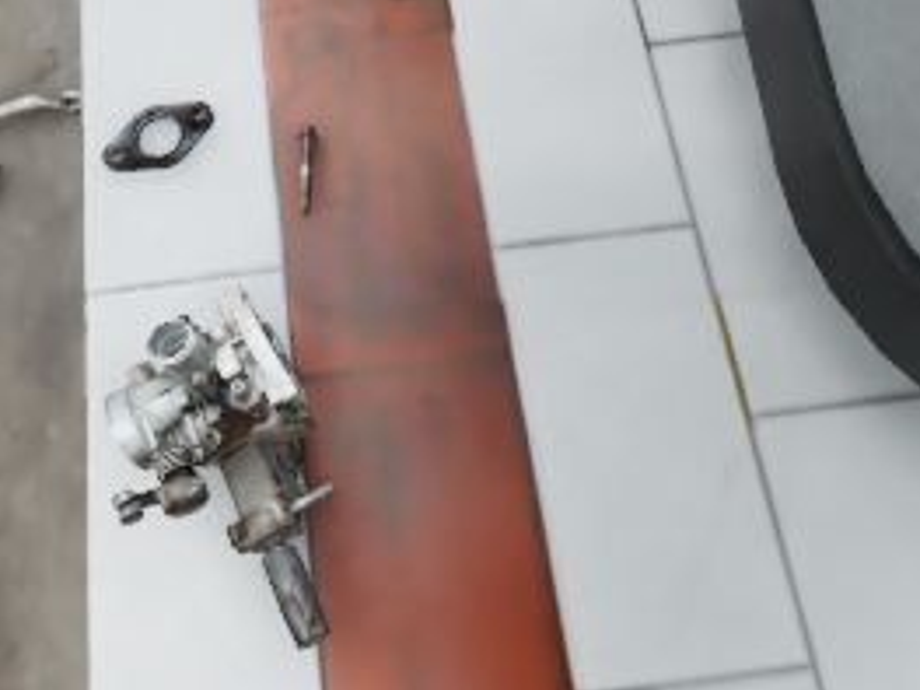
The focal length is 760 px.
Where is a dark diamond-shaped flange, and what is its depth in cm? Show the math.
Pixel: (124, 141)
Edges: (124, 171), (194, 101)
Size in the image = √((194 - 124)² + (171 - 101)²) = 99 px
Real size ≈ 5.3 cm
Distance from the camera = focal length × real size / size in the image = 760 × 5.3 / 99 = 40.7 cm
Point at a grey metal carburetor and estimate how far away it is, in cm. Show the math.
Pixel: (246, 383)
Edges: (153, 333), (304, 650)
Size in the image = √((304 - 153)² + (650 - 333)²) = 351 px
Real size ≈ 13.6 cm
Distance from the camera = focal length × real size / size in the image = 760 × 13.6 / 351 = 29.4 cm
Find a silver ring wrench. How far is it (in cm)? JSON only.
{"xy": [43, 106], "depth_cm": 45.2}
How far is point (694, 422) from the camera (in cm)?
36.2
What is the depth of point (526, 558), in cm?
34.5
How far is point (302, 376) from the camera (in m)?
0.371
